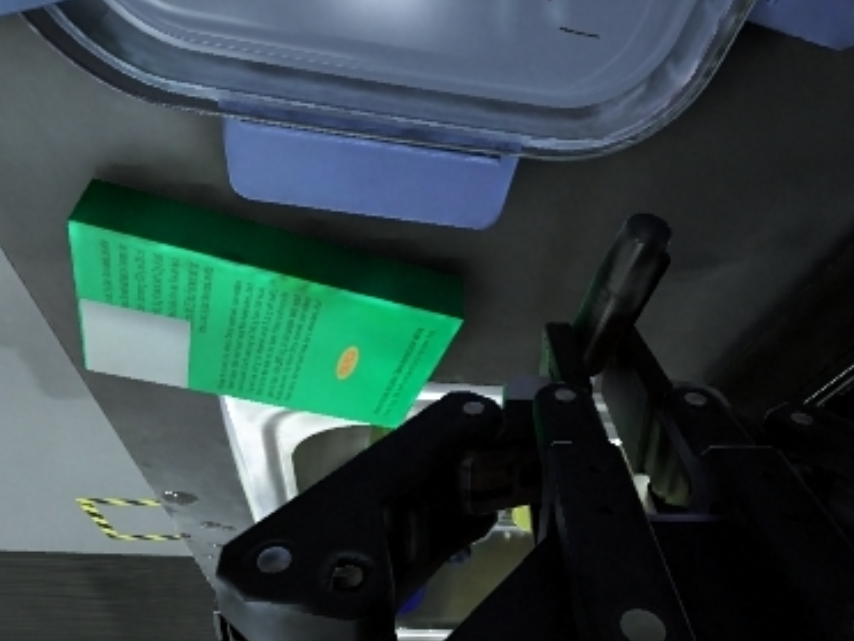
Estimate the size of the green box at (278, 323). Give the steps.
Real span ~ 12.7 cm
Edges: (73, 268), (435, 366)
Span in the image = sqrt((435 - 73)**2 + (366 - 268)**2) = 375 px
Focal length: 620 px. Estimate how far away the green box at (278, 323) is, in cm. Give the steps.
Distance = focal length * real span / span in the image = 620 * 12.7 / 375 = 21.0 cm
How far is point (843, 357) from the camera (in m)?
0.201
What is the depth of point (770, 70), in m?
0.170
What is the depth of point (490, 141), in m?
0.170
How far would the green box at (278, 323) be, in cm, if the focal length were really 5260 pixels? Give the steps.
Distance = focal length * real span / span in the image = 5260 * 12.7 / 375 = 178.1 cm
